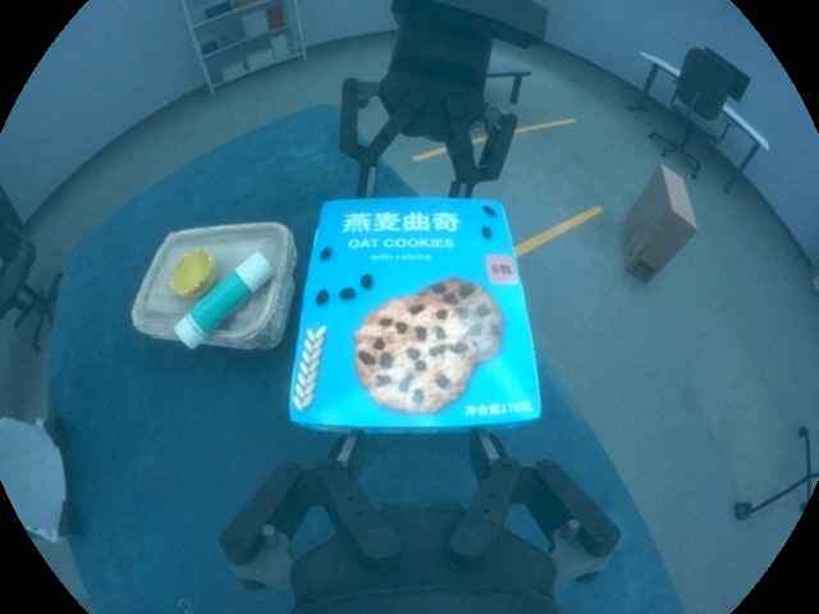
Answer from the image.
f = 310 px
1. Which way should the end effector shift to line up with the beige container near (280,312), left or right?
Left.
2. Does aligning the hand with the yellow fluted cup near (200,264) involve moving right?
No.
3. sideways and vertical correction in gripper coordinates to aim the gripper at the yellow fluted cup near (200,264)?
0.191 metres left, then 0.111 metres up.
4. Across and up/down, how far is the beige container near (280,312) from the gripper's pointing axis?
0.113 metres left, then 0.066 metres up.
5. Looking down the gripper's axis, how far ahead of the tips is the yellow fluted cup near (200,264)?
0.072 metres.
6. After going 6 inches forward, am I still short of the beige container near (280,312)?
No.
